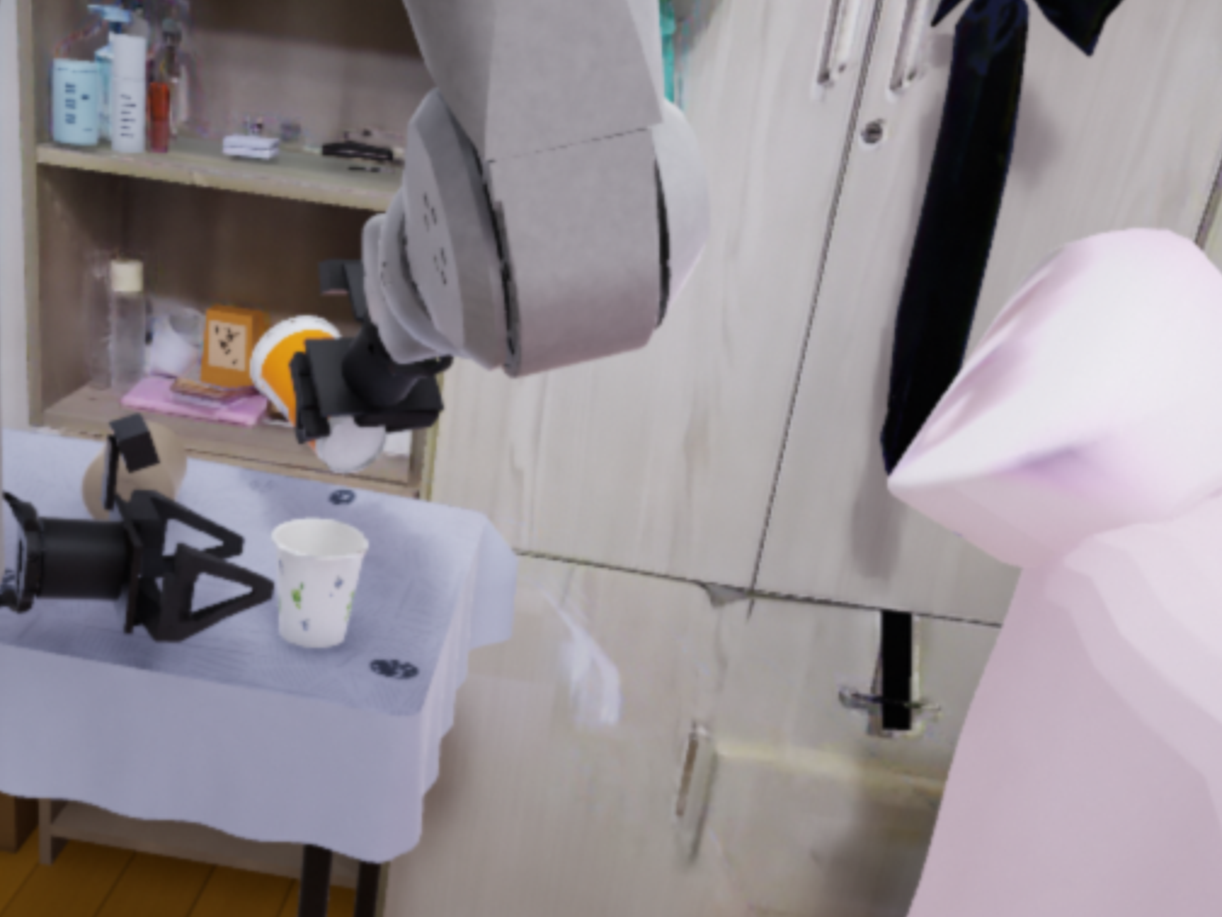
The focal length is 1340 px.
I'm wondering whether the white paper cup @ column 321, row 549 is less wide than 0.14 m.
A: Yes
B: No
A: Yes
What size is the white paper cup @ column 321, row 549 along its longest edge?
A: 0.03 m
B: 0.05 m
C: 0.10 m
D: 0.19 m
C: 0.10 m
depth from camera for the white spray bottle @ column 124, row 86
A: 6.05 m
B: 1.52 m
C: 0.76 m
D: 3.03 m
B: 1.52 m
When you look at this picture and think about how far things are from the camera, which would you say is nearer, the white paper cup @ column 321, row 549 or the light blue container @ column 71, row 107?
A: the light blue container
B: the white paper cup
B: the white paper cup
